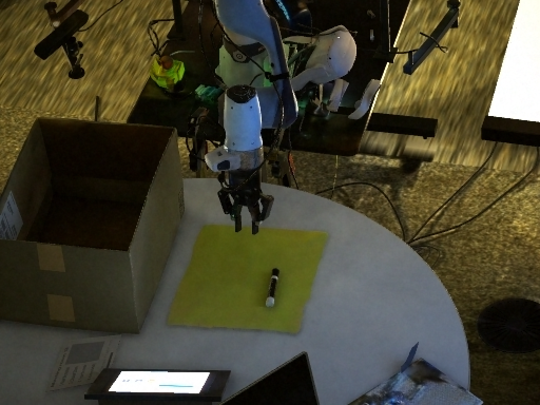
<question>For this photo, is the spot at (497, 230) or the white curved shell at (370, 93) closer to the camera?</question>
<answer>The white curved shell at (370, 93).</answer>
<question>what depth is the yellow-green cloth at (234, 297) at
I need it in feet. Write numbers in words.</question>
<answer>Fifteen feet.</answer>
<question>From the printed paper card at (83, 370), how far is the yellow-green faceted block at (165, 72) in feet? Write numbers in words.</question>
<answer>Three feet.</answer>
<question>What's nearer the camera in this picture, the spot at (109, 189) or the spot at (519, 197)?</question>
<answer>The spot at (109, 189).</answer>
<question>distance from camera to the yellow-green faceted block at (165, 72) in feet? Write numbers in words.</question>
<answer>Seventeen feet.</answer>
<question>Estimate the camera's range to the black marker at (273, 290). I need it in feet. Write numbers in words.</question>
<answer>Fifteen feet.</answer>
<question>What's farther from the viewpoint: the spot at (502, 123) or the spot at (152, 216)?</question>
<answer>The spot at (502, 123).</answer>
